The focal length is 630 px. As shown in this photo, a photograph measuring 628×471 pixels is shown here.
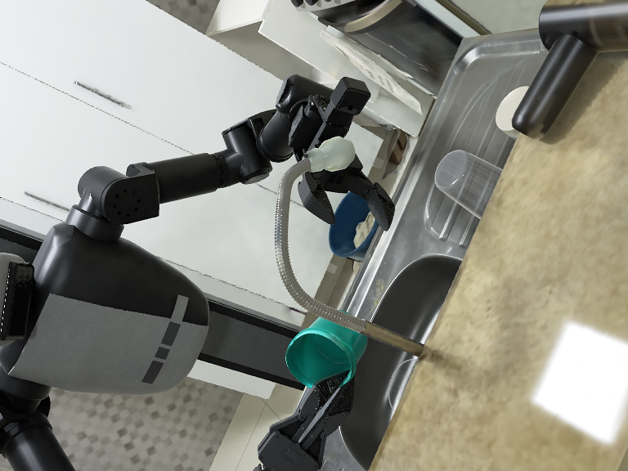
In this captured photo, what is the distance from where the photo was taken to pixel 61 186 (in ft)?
6.90

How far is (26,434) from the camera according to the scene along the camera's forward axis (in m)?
1.13

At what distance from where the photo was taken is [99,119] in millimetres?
2117

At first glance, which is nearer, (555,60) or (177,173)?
(555,60)

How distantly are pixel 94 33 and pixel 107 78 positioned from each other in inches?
5.75

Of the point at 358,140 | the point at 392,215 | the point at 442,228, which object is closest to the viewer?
the point at 392,215

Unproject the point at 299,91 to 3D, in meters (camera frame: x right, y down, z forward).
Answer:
(-0.025, -0.250, 1.096)

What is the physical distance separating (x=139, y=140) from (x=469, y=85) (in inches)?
53.38

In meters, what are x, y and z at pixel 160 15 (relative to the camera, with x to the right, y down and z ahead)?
(-0.522, -0.747, 2.143)

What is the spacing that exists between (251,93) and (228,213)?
1.486ft

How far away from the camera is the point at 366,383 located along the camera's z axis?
116.5 centimetres

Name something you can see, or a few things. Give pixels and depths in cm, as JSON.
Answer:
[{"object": "tap", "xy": [344, 153], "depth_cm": 73.3}, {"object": "towel", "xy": [363, 60], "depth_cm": 184.7}]

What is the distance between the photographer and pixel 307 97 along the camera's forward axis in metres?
1.10

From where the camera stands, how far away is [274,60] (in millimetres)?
2643

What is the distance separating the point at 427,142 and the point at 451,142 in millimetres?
63

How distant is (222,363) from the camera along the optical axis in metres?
1.55

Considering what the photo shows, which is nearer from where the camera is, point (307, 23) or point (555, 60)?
point (555, 60)

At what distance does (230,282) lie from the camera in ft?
8.00
